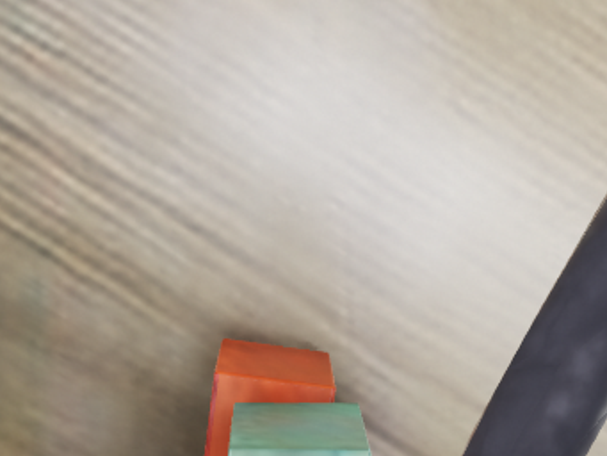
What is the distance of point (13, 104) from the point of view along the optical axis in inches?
9.06

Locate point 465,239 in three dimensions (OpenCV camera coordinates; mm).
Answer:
(43, 3, 239)

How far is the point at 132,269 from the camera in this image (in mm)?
237

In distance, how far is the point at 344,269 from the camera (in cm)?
23.9

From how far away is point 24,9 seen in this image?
0.23 m

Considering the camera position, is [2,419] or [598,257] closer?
[598,257]

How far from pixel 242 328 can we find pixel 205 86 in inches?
2.55

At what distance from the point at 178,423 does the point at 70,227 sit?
0.06m

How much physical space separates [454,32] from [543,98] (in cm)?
2.9

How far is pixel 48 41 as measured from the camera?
228mm

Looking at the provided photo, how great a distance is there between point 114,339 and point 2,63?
0.08 m

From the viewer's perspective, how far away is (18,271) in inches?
9.31

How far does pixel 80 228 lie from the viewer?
0.23 metres

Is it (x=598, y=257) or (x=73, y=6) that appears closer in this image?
(x=598, y=257)

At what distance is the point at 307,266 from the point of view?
0.24m

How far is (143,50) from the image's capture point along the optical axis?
0.752 feet

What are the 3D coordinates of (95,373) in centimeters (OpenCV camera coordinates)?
(-5.7, 4.0, 24.1)

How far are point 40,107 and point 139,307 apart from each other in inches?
2.28

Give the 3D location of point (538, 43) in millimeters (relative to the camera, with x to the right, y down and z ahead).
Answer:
(60, -47, 232)

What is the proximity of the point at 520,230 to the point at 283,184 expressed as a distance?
6.4 centimetres
